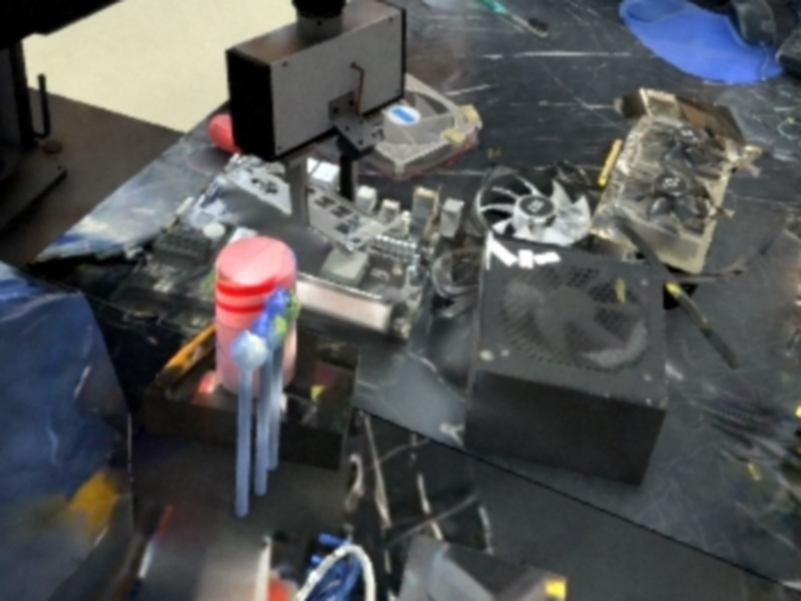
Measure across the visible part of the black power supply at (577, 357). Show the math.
True size ≈ 17.9 cm
Opposite edges: (553, 467), (600, 255)
Apparent size = √((600 - 553)² + (467 - 255)²) = 217 px
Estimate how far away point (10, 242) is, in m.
1.469
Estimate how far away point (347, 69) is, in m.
0.882
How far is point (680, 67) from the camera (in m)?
1.377
